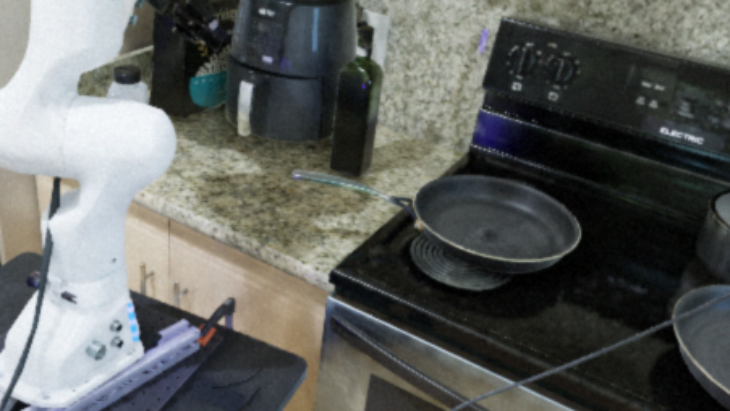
The real width of the dark glass bottle at (360, 131) is roughly 0.09 meters.
Physically, the dark glass bottle at (360, 131) is about 0.27 meters in length.
The range from the camera to the air fryer at (305, 42) is 1.51 meters.
